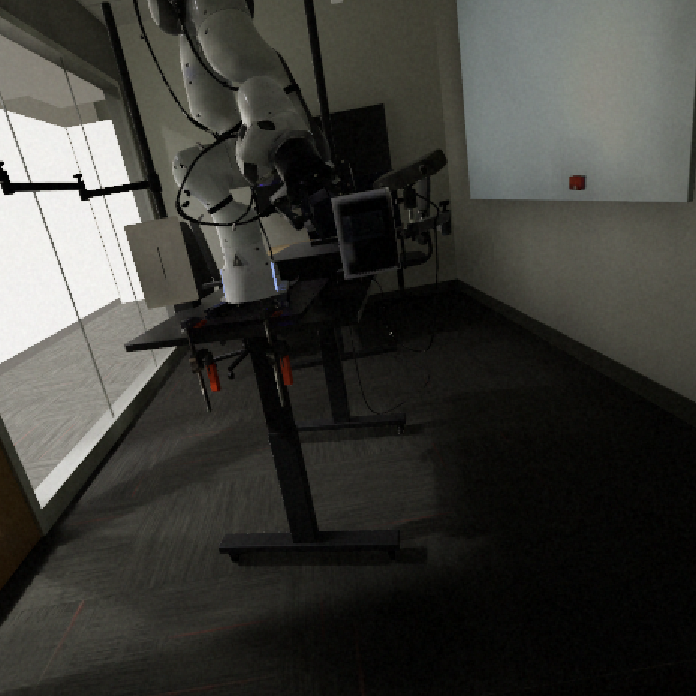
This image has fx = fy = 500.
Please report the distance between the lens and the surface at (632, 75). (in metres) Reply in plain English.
The camera sees the surface at (632, 75) at a depth of 2.06m.
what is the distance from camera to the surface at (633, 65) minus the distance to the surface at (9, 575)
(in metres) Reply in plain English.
Along the viewing axis, the surface at (633, 65) lies beyond the surface at (9, 575) by 0.30m.
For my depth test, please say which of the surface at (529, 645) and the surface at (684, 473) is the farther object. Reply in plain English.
Between the surface at (529, 645) and the surface at (684, 473), the one lying at greater depth is the surface at (684, 473).
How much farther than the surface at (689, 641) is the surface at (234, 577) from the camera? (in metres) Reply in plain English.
The offset in depth of the surface at (234, 577) relative to the surface at (689, 641) is 0.41m.
